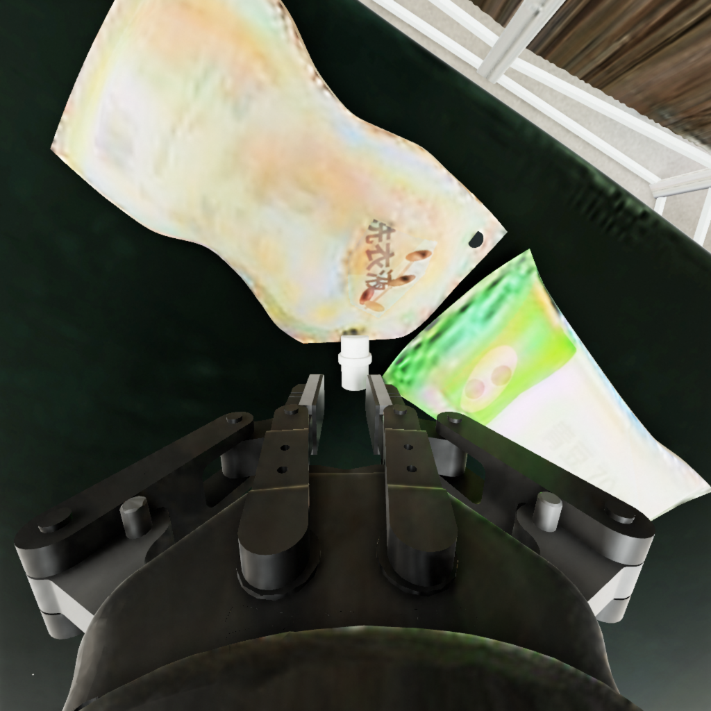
**Question:** Relative to point (x=400, y=114), how far back does the folding screen at pixel (x=652, y=68) sit? A rough figure will do.
**Answer:** 40cm

**Question:** Relative to point (x=87, y=556), how far back does the beige spout pouch at pixel (x=238, y=110) sit? A rough figure will do.
**Answer:** 6cm

**Question:** Relative to point (x=336, y=159), how far back does point (x=347, y=344) sit? A rough figure will do.
**Answer:** 3cm

**Question:** Relative to point (x=335, y=705), how far back does point (x=208, y=458) sit? A rough figure will do.
**Answer:** 7cm

**Question:** How far into the scene is point (x=600, y=53), counting from the camera? A rough figure will do.
**Answer:** 56cm

**Question:** How far apart, point to point, are the folding screen at pixel (x=652, y=68) and the beige spout pouch at pixel (x=238, y=110)? A rough figure will do.
**Answer:** 82cm

**Question:** If you measured straight from point (x=336, y=159) to point (x=400, y=114) with a ruler, what would you get? A rough figure will do.
**Answer:** 4cm

